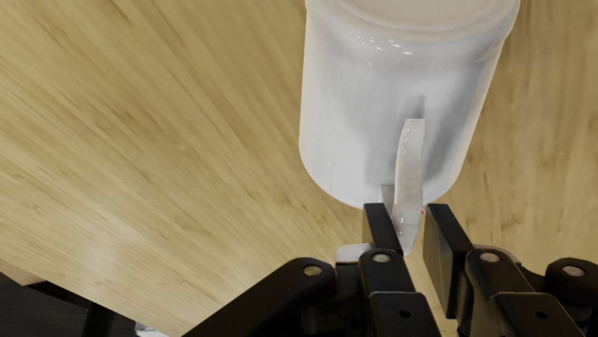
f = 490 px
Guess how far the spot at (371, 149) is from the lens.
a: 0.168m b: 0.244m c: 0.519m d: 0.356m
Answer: a
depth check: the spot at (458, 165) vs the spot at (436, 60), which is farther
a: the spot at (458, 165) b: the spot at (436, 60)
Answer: a
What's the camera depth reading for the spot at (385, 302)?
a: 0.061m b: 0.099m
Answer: b
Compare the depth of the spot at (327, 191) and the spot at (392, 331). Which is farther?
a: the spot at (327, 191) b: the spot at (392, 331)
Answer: a
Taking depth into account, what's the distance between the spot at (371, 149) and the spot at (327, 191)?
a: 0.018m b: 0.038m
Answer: b
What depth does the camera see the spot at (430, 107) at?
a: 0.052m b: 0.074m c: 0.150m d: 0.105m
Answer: c
